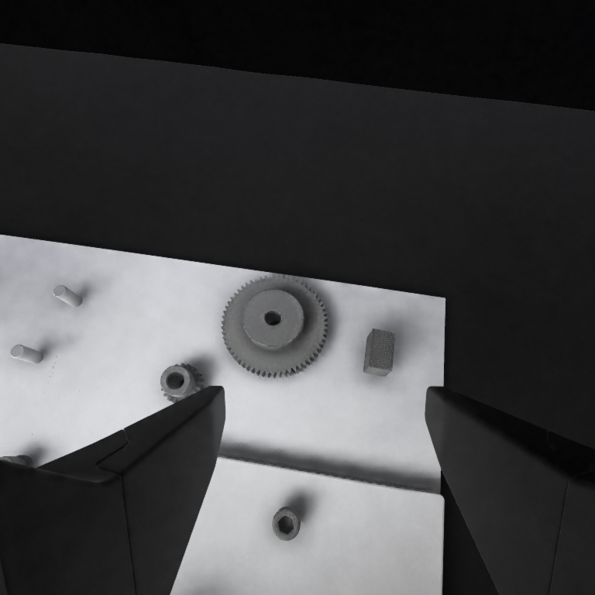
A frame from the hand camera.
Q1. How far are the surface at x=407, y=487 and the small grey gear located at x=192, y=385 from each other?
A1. 12.6 centimeters

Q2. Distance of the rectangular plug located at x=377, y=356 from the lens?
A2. 20.4 centimeters

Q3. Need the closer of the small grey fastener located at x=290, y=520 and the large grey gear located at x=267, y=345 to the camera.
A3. the small grey fastener

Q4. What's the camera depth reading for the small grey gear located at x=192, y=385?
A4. 21.2 centimeters

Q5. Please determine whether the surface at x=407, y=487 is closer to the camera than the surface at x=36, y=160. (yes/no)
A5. yes

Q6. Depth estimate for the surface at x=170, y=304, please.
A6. 24.5 centimeters

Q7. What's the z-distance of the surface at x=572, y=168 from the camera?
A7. 28.5 centimeters

